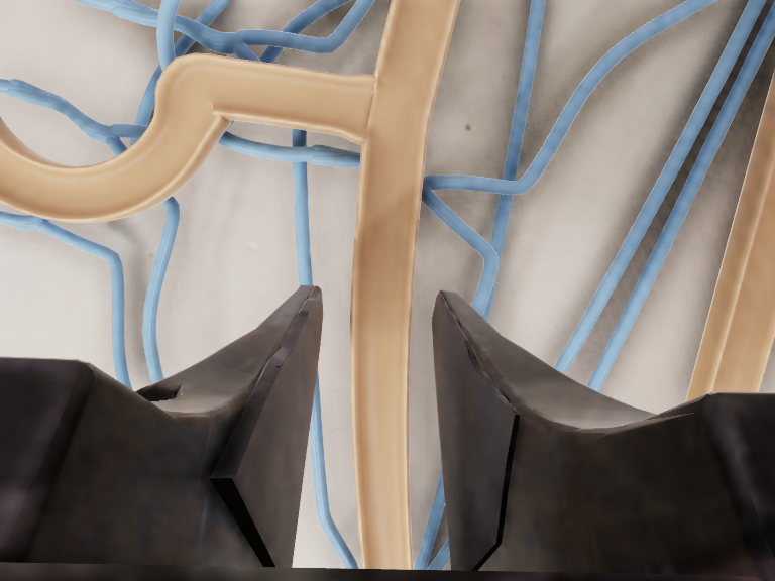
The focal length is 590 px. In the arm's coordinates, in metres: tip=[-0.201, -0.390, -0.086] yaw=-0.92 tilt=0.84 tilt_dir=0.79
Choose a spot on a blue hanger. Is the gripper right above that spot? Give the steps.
Blue hanger: at (656, 261)
Spot straight below the gripper: (384, 277)
Gap right in the picture ≈ 0.072 m
Gap up in the picture ≈ 0.005 m
Picture right, in the arm's axes = (cos(yaw), sin(yaw)) = (cos(-0.92), sin(-0.92)) = (0.606, -0.796)
Picture up, in the arm's axes = (-sin(yaw), cos(yaw)) = (0.796, 0.606)
Move = gap right × picture right + gap up × picture up = 0.072 × (0.606, -0.796) + 0.005 × (0.796, 0.606) = (0.048, -0.054) m
New position = tip + move = (-0.201, -0.390) + (0.048, -0.054) = (-0.153, -0.444) m
Distance to move = √(0.048² + (-0.054)²) = 0.072 m
Lined up (within 0.02 m)? 0.072 ≥ 0.02, so no
